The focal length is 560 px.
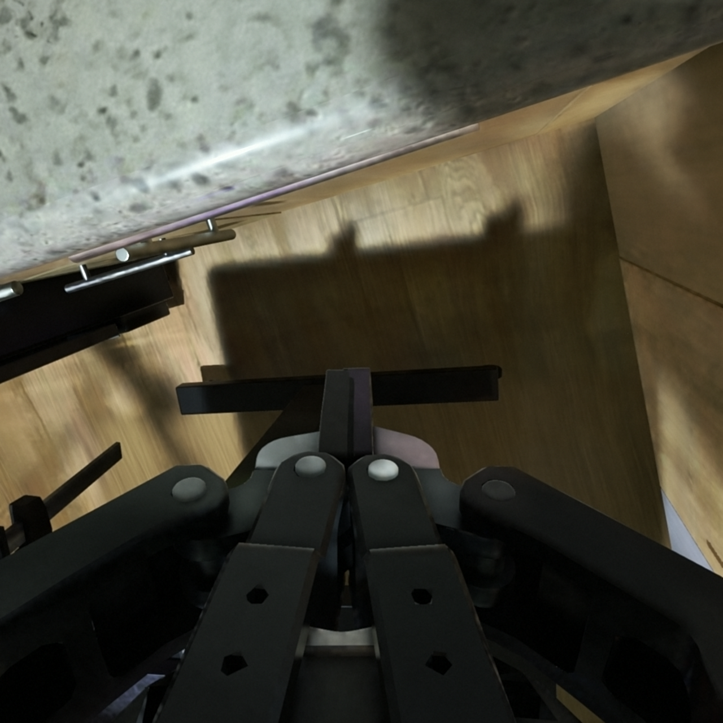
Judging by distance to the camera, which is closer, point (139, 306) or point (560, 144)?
point (560, 144)

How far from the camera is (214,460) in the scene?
4.100 ft

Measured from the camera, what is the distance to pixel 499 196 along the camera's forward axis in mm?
976

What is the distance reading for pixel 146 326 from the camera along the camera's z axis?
1182 millimetres

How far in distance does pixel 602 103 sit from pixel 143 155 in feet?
1.942

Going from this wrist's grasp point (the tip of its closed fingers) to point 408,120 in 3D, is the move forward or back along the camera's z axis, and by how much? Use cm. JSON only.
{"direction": "forward", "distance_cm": 2.6}

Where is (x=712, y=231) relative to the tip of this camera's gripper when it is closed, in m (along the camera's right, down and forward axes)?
(0.308, -0.123, 0.344)

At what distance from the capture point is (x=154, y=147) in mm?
179

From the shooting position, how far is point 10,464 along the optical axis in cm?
136.5

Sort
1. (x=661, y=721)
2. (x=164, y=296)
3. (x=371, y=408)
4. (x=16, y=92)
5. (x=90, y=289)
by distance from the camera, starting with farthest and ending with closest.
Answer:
(x=164, y=296), (x=90, y=289), (x=16, y=92), (x=371, y=408), (x=661, y=721)

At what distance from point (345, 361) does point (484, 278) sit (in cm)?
31.6

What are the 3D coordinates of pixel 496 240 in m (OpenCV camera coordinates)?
(0.242, -0.217, 0.998)

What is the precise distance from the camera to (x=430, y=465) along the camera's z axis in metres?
0.104

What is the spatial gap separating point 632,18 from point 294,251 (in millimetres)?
957

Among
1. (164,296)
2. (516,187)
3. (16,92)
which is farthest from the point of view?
(164,296)

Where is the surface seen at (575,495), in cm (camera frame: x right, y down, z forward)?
(42.9, 26.8, 111.3)

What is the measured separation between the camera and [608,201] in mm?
946

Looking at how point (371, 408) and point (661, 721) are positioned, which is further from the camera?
point (371, 408)

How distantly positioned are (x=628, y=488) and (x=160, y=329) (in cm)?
100.4

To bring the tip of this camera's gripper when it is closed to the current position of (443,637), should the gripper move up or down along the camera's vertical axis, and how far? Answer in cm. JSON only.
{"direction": "down", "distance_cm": 2.0}

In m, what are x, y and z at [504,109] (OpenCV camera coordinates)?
(0.043, -0.075, 0.167)

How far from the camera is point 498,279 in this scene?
1017 millimetres

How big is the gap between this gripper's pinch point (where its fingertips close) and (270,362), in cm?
103.0

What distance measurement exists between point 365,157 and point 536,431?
0.993m

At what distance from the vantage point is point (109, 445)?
1.292m

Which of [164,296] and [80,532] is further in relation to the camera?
[164,296]
